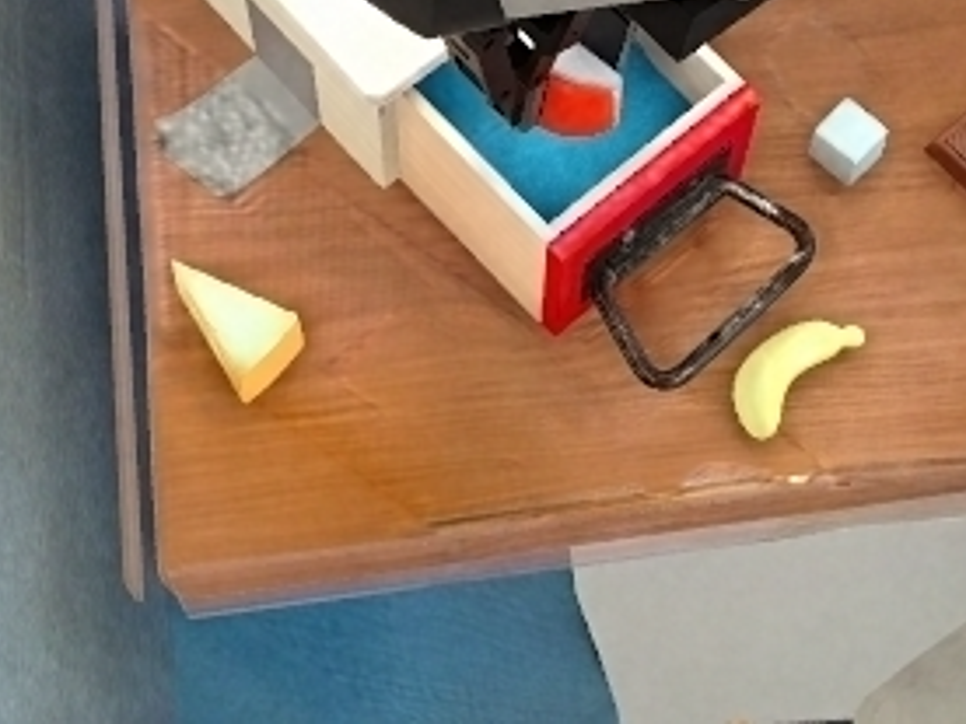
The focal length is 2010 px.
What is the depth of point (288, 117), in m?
0.91
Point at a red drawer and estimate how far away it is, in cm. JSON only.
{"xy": [642, 197], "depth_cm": 81.4}
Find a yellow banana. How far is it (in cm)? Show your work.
Position in the image: (792, 351)
Edges: (739, 418), (829, 324)
Apparent size = sqrt((829 - 739)**2 + (418 - 324)**2) = 130 px
Actual size ~ 5.7 cm
Depth = focal length * actual size / apparent size = 2010 * 5.7 / 130 = 88.1 cm
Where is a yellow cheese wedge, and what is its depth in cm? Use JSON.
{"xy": [250, 348], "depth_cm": 82.7}
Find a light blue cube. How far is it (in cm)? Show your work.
Position in the image: (852, 145)
Edges: (823, 167), (871, 119)
Apparent size = sqrt((871 - 823)**2 + (167 - 119)**2) = 68 px
Actual size ~ 3.1 cm
Depth = focal length * actual size / apparent size = 2010 * 3.1 / 68 = 91.6 cm
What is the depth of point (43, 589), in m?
0.86
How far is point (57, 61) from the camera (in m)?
1.02
